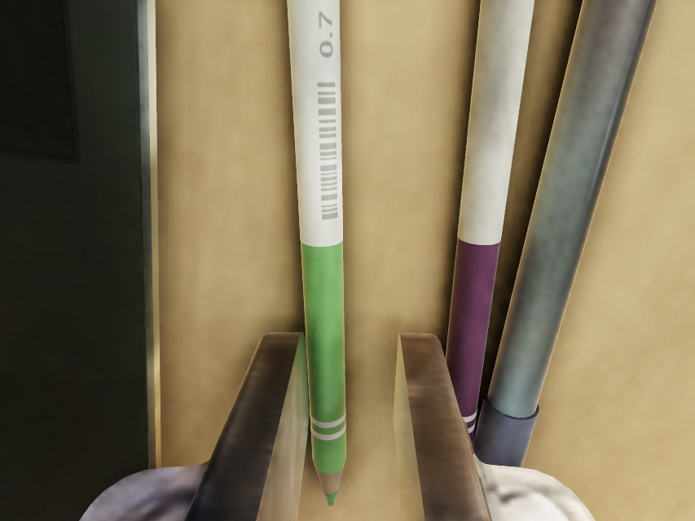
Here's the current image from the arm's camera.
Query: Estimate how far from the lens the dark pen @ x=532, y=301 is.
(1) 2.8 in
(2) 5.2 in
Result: 1
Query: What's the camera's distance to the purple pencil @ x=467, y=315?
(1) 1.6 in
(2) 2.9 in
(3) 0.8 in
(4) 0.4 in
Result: 2
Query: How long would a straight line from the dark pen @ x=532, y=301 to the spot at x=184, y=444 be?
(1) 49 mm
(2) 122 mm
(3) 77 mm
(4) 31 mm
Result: 3
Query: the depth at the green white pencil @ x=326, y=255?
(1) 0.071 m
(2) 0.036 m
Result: 1
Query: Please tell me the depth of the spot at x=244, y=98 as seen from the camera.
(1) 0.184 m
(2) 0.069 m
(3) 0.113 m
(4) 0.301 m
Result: 2
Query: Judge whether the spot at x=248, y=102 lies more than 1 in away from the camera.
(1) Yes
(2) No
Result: 1
